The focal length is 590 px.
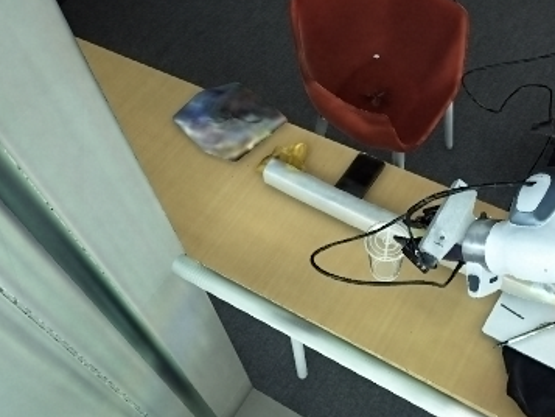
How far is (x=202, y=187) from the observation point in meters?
1.49

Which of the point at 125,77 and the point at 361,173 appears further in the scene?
the point at 125,77

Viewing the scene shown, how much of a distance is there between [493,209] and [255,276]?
22.48 inches

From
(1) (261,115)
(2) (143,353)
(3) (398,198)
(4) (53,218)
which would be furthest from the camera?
(1) (261,115)

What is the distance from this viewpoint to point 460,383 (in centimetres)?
112.7

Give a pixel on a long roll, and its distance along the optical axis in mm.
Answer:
(291,182), 1397 mm

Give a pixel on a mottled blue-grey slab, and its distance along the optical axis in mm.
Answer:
[216, 109], 1610 mm

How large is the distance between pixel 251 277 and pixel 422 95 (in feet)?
3.46

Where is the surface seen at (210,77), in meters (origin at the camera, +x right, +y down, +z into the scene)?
(-0.294, -0.582, 2.746)

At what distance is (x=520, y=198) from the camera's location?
0.89 meters

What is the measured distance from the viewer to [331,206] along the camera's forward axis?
1.35 m

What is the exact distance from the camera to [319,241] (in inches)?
53.43

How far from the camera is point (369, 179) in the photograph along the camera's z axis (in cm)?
143.0

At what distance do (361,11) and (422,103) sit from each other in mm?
384

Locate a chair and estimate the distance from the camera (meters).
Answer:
(386, 45), 2.144 meters

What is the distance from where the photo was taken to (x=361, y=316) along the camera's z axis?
1237 millimetres

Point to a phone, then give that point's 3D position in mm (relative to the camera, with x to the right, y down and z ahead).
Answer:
(361, 182), at (203, -60, 1428)

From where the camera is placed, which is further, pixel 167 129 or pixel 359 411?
pixel 359 411

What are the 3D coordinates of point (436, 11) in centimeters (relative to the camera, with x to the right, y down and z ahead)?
(52.5, -64.4, 198.7)

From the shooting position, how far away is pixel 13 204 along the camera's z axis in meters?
0.78

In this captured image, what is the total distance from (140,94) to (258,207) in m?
0.53
